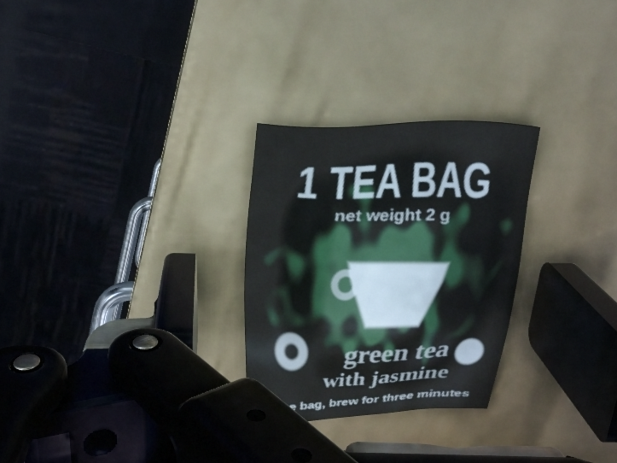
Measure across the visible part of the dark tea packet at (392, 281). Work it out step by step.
Actual size ~ 7.2 cm
Opposite edges: (392, 124), (392, 412)
Size in pixels = 412 - 124 = 288 px
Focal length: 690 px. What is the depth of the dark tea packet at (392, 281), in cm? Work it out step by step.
Depth = focal length * actual size / size in pixels = 690 * 7.2 / 288 = 17.2 cm
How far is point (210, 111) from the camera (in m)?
0.154
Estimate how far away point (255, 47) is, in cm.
15.0
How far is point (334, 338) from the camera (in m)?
0.165
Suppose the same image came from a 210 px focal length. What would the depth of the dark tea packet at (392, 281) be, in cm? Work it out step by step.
Depth = focal length * actual size / size in pixels = 210 * 7.2 / 288 = 5.2 cm
